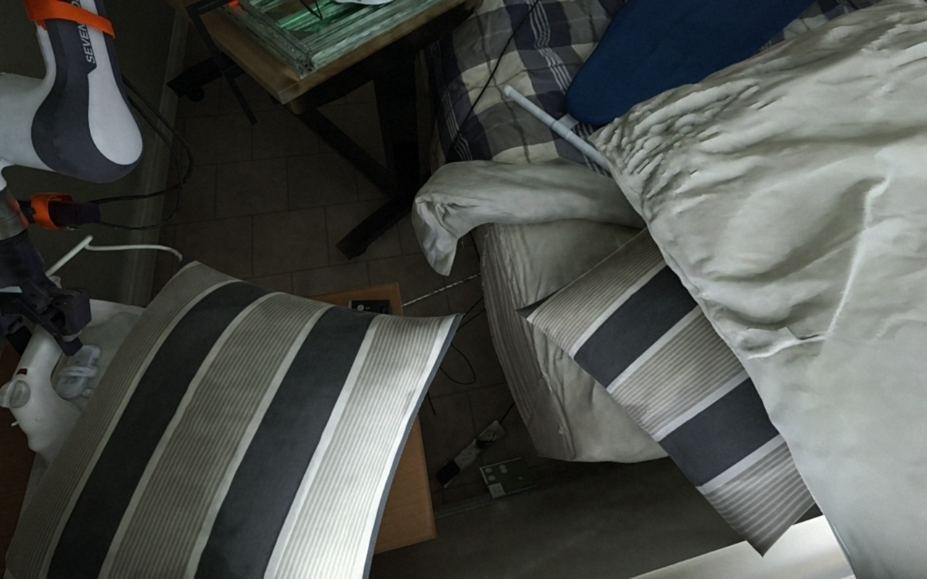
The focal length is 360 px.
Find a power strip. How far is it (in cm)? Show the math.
Location: (472, 454)
Opposite edges: (438, 481), (500, 425)
Size in the image = √((500 - 438)² + (481 - 425)²) = 84 px
Physical size ≈ 25.3 cm
Distance from the camera = focal length × physical size / size in the image = 360 × 25.3 / 84 = 108.4 cm
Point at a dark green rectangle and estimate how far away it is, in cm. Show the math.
Location: (509, 478)
Opposite edges: (486, 483), (529, 471)
Size in the image = √((529 - 486)² + (483 - 471)²) = 45 px
Physical size ≈ 13.8 cm
Distance from the camera = focal length × physical size / size in the image = 360 × 13.8 / 45 = 110.4 cm
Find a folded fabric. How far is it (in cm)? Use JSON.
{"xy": [566, 196], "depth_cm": 70.8}
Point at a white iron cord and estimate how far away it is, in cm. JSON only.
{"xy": [89, 237], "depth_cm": 49.5}
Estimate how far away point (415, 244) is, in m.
1.439
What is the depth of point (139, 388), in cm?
42.1
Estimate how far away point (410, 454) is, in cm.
58.8
